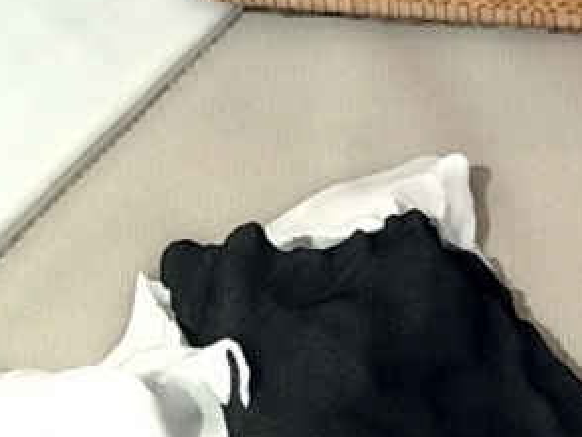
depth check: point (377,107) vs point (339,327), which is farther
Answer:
The farther one is point (377,107).
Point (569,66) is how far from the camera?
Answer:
The camera is 759 millimeters from point (569,66).
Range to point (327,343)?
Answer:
572 millimeters.
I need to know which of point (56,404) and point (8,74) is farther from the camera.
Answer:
Point (8,74) is deeper.
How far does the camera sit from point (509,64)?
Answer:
760 millimeters, roughly.
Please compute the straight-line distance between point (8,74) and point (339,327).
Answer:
Straight line: 264 millimeters.
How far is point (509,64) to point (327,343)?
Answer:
~257 millimeters
